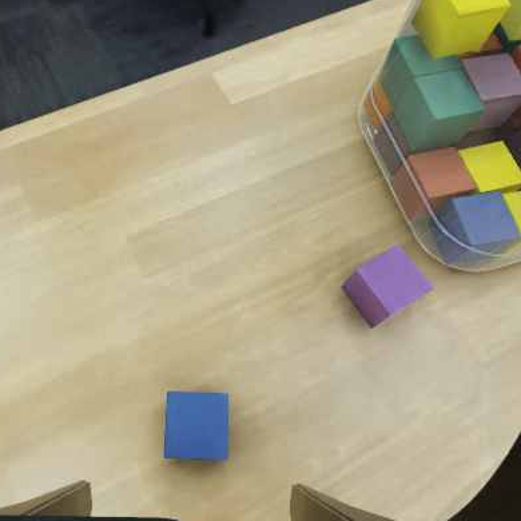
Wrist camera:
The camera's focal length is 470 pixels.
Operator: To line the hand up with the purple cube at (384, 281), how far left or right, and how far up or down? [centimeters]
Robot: 8.5 cm right, 3.1 cm up
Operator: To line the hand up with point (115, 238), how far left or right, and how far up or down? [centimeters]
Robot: 4.3 cm left, 3.6 cm up
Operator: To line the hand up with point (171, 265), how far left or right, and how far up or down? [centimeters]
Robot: 1.3 cm left, 2.5 cm up
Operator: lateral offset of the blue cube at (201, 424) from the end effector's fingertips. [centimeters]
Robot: 0.3 cm right
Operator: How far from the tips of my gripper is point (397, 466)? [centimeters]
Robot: 10.9 cm
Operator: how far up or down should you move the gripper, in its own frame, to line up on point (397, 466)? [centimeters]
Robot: 4.1 cm down
